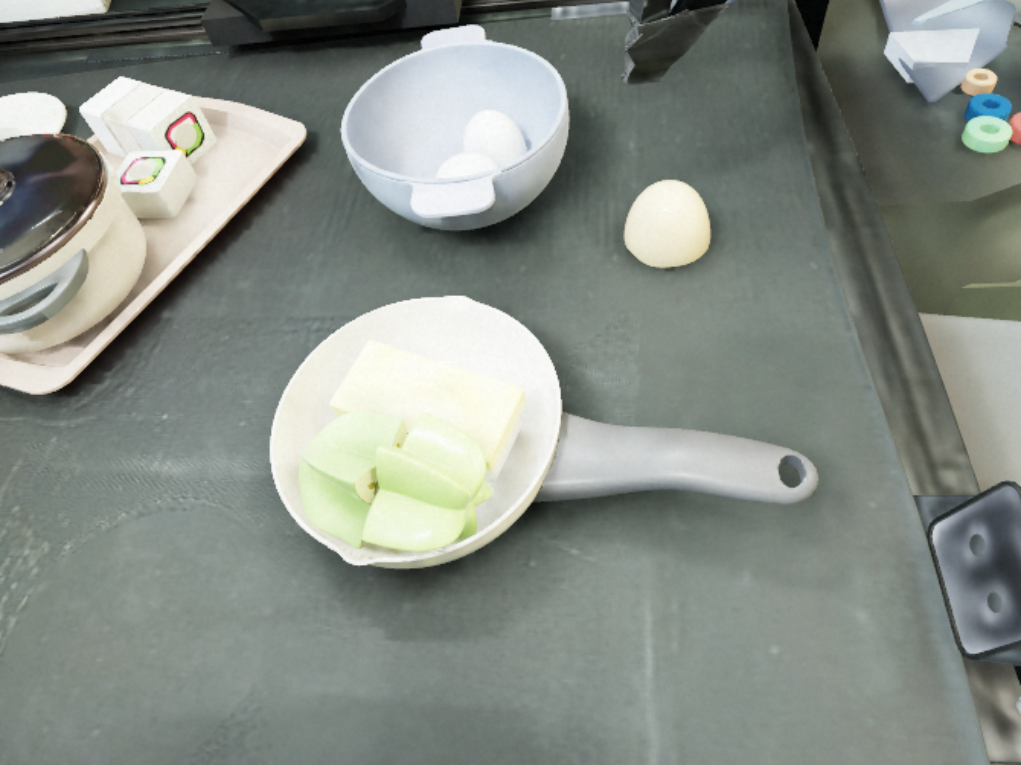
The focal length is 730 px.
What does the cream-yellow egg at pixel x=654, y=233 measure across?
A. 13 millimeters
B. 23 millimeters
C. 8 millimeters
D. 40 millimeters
D
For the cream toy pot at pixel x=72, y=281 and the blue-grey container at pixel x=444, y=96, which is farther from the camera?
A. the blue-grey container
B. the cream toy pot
A
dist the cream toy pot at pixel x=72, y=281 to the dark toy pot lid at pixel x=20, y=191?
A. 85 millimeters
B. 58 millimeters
B
